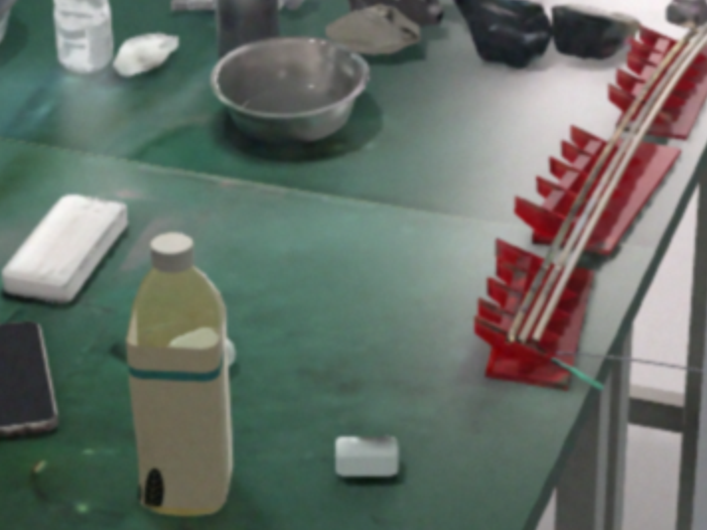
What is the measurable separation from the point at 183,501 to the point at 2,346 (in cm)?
28.3

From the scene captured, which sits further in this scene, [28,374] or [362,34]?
[362,34]

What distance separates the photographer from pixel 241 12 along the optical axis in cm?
257.8

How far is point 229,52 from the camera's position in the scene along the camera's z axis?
8.555ft

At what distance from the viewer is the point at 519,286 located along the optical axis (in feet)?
7.33

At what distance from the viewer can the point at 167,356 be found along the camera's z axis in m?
1.94

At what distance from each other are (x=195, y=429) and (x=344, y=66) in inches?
27.55

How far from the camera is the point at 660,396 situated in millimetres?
3112

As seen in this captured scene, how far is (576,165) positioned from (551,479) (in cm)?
43.8

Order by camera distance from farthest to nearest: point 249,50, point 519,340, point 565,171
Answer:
point 249,50 → point 565,171 → point 519,340

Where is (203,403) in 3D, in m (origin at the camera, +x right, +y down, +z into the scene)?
(-0.114, 0.106, 1.955)

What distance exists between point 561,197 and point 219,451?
1.704 feet

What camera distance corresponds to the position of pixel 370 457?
204.6cm

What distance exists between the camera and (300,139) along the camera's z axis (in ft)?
8.22

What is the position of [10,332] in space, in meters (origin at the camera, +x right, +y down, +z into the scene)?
(-0.297, 0.058, 2.222)

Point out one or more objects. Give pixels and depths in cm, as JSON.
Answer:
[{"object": "smartphone", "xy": [22, 392], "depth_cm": 214.6}, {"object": "clear water bottle", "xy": [78, 28], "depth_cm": 261.1}, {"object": "metal bowl", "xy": [294, 82], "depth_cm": 260.8}, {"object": "white power bank", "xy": [74, 241], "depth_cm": 232.5}]

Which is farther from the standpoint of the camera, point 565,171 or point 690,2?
point 690,2

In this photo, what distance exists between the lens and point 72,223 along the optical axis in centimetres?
235.2
